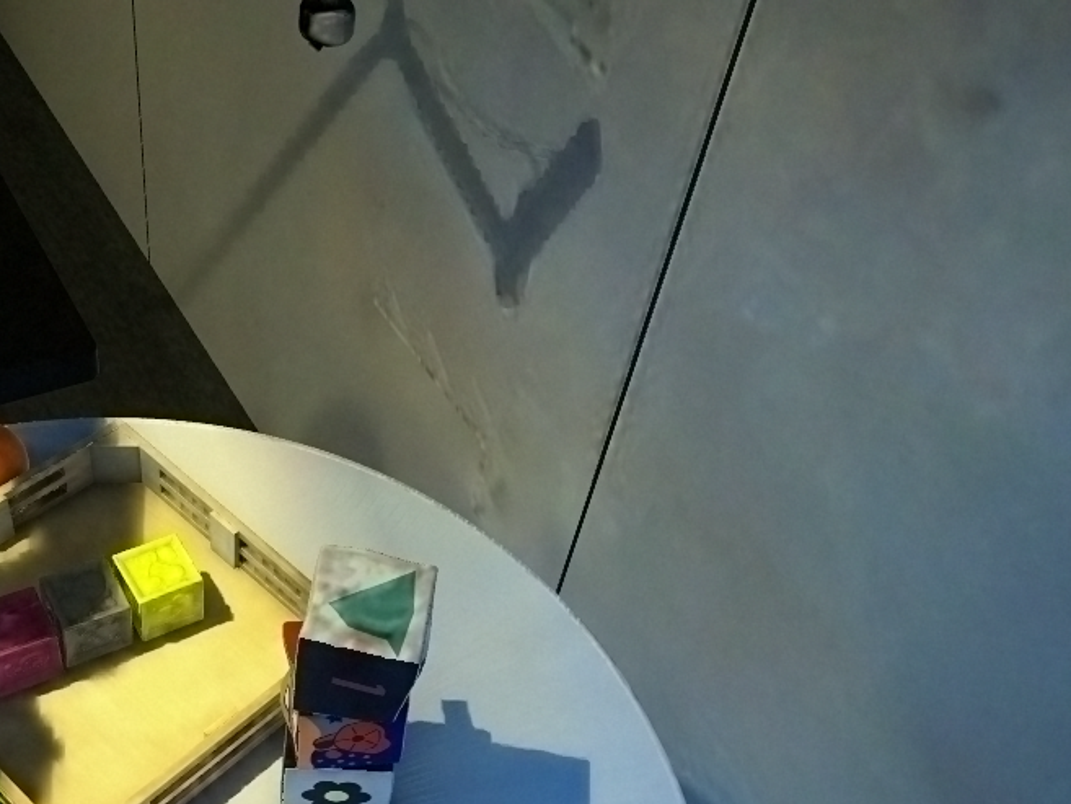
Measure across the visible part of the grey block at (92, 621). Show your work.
True size ≈ 7.4 cm
Endpoints: (72, 566), (104, 653)
Size in pixels = √((104 − 72)² + (653 − 566)²) = 93 px
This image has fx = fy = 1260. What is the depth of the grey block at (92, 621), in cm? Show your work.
Distance from the camera = focal length × true size / size in pixels = 1260 × 7.4 / 93 = 100.3 cm
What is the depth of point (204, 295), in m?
2.645
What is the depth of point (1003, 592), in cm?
105.7
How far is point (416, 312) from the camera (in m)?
1.824
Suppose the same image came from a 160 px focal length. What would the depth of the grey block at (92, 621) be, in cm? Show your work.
Distance from the camera = focal length × true size / size in pixels = 160 × 7.4 / 93 = 12.7 cm
